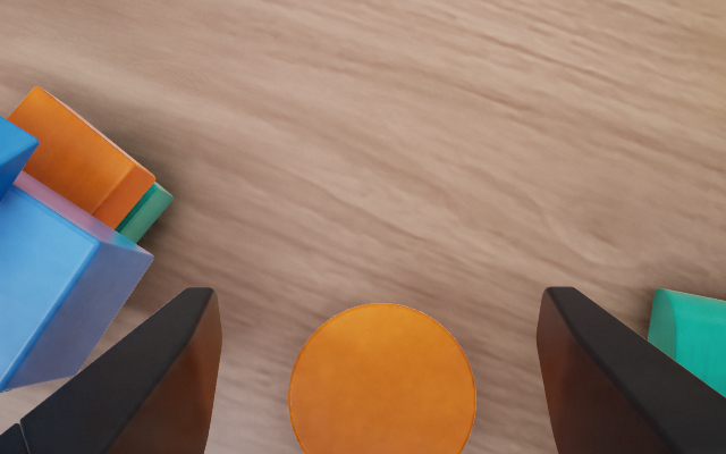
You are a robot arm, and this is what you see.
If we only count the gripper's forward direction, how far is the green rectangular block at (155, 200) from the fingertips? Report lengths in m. 0.060 m more.
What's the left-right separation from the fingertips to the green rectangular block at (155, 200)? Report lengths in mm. My estimate is 50 mm left.
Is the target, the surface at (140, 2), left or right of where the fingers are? It's left for the surface at (140, 2).
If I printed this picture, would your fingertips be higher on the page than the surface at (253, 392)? Yep.
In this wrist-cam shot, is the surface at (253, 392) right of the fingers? Nope
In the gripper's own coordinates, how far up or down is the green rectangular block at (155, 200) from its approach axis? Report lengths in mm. Move 13 mm down.
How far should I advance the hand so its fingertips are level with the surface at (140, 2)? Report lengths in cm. Approximately 10.1 cm.
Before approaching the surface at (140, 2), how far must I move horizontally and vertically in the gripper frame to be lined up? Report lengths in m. Move the gripper 0.059 m left and 0.023 m up.
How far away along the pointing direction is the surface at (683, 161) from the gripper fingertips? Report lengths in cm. Approx. 7.4 cm.
